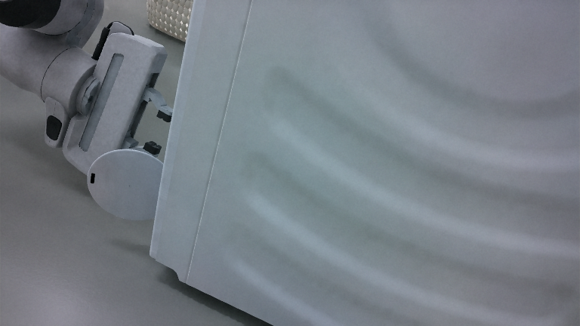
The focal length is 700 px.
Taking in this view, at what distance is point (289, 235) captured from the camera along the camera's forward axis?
0.76m

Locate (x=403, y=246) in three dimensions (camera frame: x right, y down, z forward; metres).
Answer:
(0.115, 0.085, 0.712)

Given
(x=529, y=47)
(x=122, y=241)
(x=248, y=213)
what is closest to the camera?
(x=529, y=47)

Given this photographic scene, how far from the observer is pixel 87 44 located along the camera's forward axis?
4.363 ft

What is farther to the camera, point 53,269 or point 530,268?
point 53,269

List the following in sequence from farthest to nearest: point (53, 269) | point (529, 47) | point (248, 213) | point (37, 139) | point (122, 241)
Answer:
point (37, 139), point (122, 241), point (53, 269), point (248, 213), point (529, 47)

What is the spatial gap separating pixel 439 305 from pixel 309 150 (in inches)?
8.33

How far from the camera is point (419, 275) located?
722 millimetres

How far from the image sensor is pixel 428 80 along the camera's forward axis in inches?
24.64

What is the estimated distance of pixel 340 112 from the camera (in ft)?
2.20

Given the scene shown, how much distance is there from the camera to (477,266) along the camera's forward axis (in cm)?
69.1

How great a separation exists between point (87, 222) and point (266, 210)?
0.958ft

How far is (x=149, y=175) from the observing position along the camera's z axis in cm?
84.7

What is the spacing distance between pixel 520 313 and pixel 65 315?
0.49m

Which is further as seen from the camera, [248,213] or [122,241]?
[122,241]

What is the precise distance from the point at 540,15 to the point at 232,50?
0.28 metres

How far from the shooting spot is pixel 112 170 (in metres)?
0.84

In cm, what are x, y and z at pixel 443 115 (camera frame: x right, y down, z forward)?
(14.0, -4.4, 63.7)

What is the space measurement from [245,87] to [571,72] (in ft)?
0.98

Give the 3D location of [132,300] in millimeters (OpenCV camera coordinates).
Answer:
(-186, 163, 828)

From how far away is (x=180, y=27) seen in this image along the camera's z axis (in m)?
1.41

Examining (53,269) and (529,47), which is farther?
(53,269)

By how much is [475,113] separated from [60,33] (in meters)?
0.57
